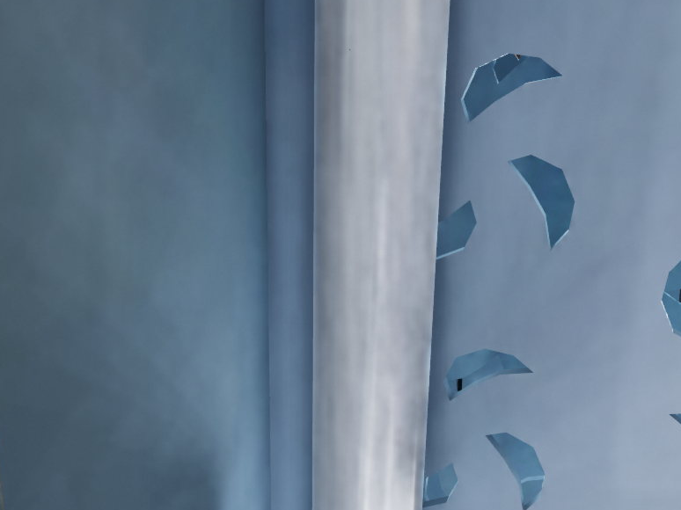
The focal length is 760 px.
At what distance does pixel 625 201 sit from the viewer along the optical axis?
0.10 meters

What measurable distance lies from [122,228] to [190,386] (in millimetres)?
26

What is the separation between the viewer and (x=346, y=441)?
0.326 ft

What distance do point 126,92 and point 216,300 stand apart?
3.2 cm

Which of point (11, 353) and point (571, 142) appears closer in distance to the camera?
point (11, 353)

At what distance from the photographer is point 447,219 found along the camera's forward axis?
14.3cm

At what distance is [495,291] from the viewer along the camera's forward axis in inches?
4.08

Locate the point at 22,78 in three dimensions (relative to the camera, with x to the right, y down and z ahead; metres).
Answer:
(-0.027, -0.015, 0.065)

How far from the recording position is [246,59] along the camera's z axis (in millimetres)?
101

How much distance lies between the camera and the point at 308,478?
0.12 meters

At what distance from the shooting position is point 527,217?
0.10 meters

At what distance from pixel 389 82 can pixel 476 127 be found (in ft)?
0.06

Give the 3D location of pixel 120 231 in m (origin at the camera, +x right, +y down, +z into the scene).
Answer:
(-0.023, -0.002, 0.080)

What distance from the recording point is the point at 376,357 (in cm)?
9.5

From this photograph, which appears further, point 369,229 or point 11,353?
point 369,229

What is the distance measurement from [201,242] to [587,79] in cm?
5.2

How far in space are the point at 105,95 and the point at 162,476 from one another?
46 millimetres

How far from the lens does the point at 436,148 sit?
9.2 centimetres

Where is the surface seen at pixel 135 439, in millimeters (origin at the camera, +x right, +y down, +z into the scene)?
(-23, 21, 87)

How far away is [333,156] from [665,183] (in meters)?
0.04
